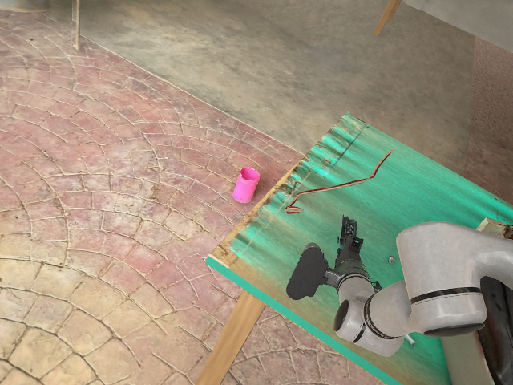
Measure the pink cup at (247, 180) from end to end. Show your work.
True size ≈ 17.7 cm
Edges: (241, 202), (252, 168)
Size in pixels = √((252 − 241)² + (202 − 168)²) = 36 px
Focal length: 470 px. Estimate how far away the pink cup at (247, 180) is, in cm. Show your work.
Depth = focal length × true size / size in pixels = 470 × 17.7 / 36 = 231.1 cm
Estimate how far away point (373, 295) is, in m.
0.582
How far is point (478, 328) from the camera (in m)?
0.439
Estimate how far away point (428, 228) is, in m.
0.463
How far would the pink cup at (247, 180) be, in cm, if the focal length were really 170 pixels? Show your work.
Depth = focal length × true size / size in pixels = 170 × 17.7 / 36 = 83.6 cm
